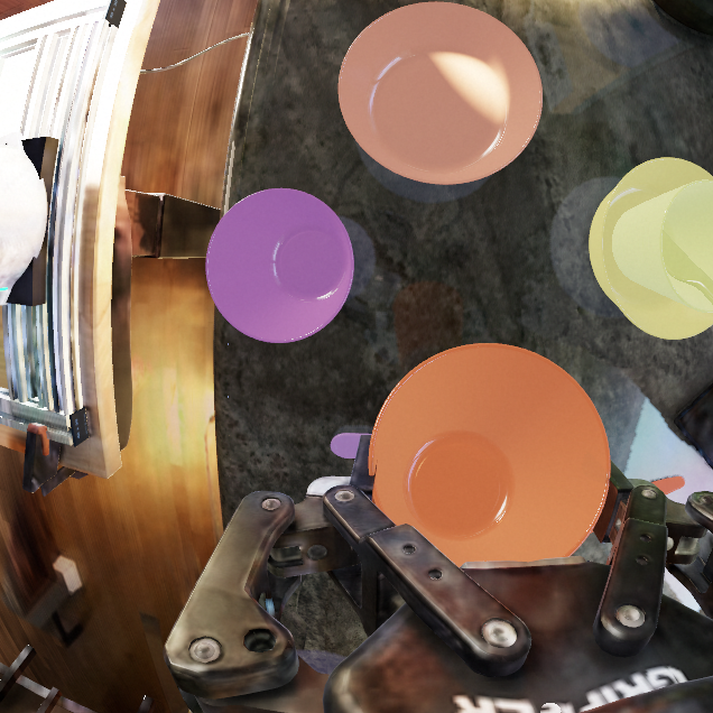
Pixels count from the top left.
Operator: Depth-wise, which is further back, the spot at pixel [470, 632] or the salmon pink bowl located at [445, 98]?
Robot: the salmon pink bowl located at [445, 98]
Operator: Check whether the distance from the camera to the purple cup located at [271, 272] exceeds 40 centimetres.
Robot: no
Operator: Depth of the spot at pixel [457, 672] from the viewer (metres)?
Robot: 0.061 metres
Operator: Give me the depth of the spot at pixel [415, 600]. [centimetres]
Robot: 7.3 centimetres
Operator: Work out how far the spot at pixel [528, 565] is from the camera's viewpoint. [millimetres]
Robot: 87 millimetres
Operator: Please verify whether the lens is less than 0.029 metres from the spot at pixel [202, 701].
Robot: no
